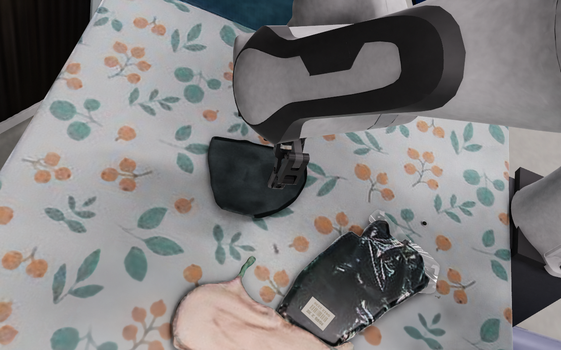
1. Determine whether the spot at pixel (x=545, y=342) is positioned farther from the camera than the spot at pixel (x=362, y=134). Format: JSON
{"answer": true}
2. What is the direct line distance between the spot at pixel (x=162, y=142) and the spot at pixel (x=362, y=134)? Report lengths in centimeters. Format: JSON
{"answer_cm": 31.2}
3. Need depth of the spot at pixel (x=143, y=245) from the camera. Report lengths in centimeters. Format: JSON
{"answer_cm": 74.4}
